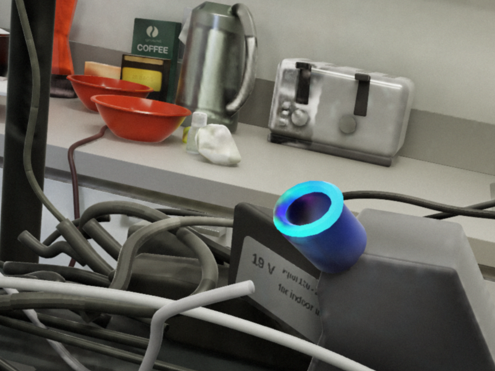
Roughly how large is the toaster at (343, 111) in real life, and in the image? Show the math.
Actual size ≈ 26.9 cm
Edge pixels: (272, 97), (407, 124)
Size in pixels = √((407 − 272)² + (124 − 97)²) = 138 px
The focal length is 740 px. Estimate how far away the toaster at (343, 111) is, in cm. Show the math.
Distance = focal length × actual size ÷ size in pixels = 740 × 26.9 ÷ 138 = 144.2 cm
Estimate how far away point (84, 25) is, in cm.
172.2
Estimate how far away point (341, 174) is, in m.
1.295
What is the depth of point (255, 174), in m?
1.166
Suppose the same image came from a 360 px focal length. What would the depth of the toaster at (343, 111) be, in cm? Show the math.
Distance = focal length × actual size ÷ size in pixels = 360 × 26.9 ÷ 138 = 70.2 cm
